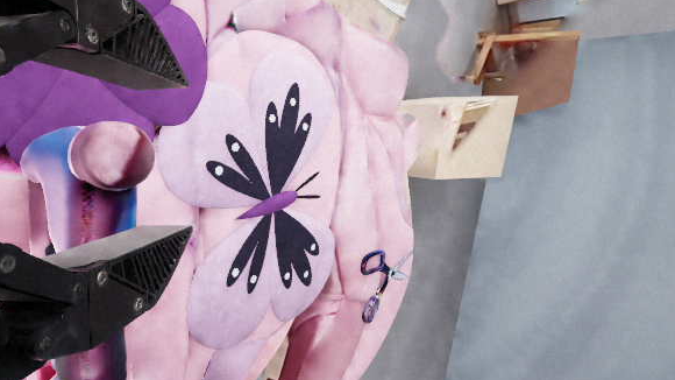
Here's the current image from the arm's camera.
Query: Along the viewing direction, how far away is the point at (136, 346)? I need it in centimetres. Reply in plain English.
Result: Along the camera's viewing axis, the point at (136, 346) is 36.0 cm out.
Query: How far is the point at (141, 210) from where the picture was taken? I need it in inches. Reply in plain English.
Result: The distance from the camera to the point at (141, 210) is 13.7 in.
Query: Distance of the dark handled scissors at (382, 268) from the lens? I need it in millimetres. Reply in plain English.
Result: The dark handled scissors at (382, 268) appears at a camera distance of 721 mm.
